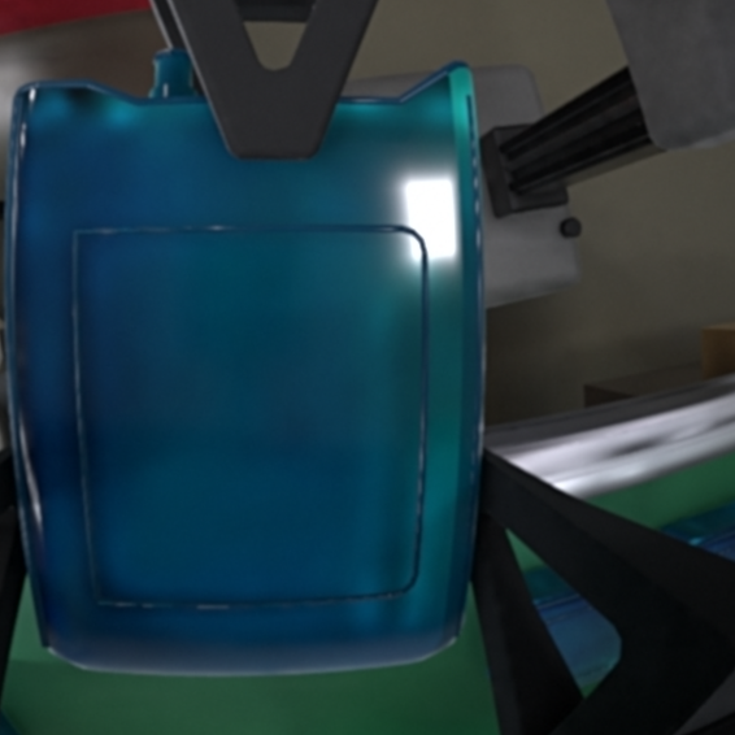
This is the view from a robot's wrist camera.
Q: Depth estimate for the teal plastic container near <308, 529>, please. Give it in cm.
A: The depth is 9.9 centimetres.
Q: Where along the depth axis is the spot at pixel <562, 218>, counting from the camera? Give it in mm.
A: Estimated at 1059 millimetres.
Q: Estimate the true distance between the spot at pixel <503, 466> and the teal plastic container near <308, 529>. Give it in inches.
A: approx 1.5 inches
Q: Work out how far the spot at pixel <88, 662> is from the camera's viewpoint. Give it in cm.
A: Maybe 9.5 centimetres.
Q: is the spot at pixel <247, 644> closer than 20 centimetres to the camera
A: Yes.
